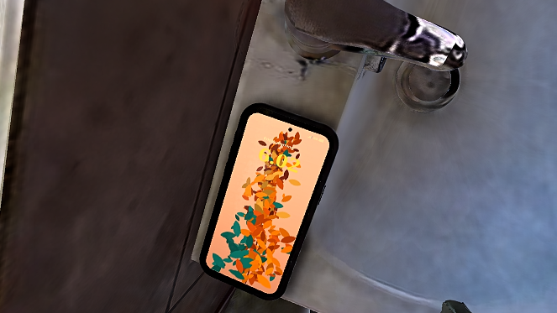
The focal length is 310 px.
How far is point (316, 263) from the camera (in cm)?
27.6
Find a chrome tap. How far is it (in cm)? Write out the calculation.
Position in the image: (317, 4)
Edges: (284, 12), (442, 26)
Span in pixels = √((442 - 284)² + (26 - 12)²) = 159 px
Physical span ≈ 8.2 cm
Distance from the camera = focal length · physical span / span in pixels = 310 · 8.2 / 159 = 16.0 cm
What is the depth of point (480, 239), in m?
0.310
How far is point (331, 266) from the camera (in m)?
0.276
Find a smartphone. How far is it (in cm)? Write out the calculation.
Position in the image: (275, 228)
Edges: (220, 186), (313, 218)
Span in pixels = √((313 - 220)² + (218 - 186)²) = 98 px
Physical span ≈ 8.3 cm
Distance from the camera = focal length · physical span / span in pixels = 310 · 8.3 / 98 = 26.3 cm
